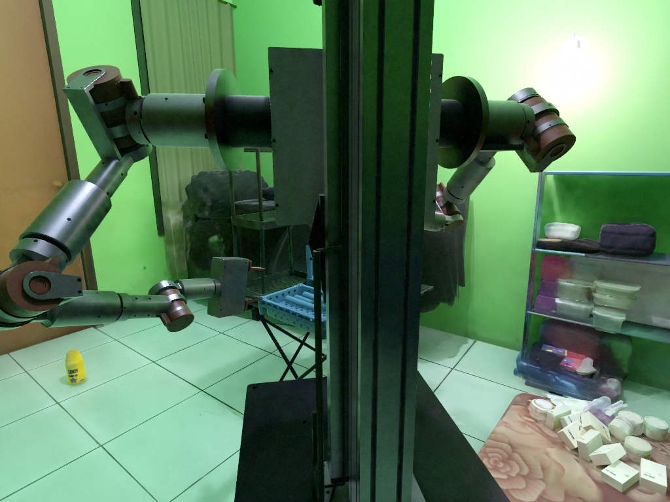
quick q: the shelf at x=652, y=333 under 300cm from the cam?
A: No
B: Yes
B

Estimate the distance from the camera to the point at x=276, y=144.
A: 171cm
B: 61cm
C: 36cm
D: 102cm
B

Which of the point at x=551, y=214 and the point at x=553, y=459 is the camera farther from?
A: the point at x=553, y=459
B: the point at x=551, y=214
B

At what distance from the camera does the light blue tray at x=304, y=287 appear?
A: 252cm
B: 127cm
B

Find the depth of the point at x=203, y=138.
A: 66cm
B: 121cm
A

Am I right that the point at x=368, y=317 is closer to the camera than the point at x=298, y=304, or not?
A: No
B: Yes
B

In this picture, how far from the camera is the cream jar at x=652, y=426?
A: 66cm
B: 128cm
B

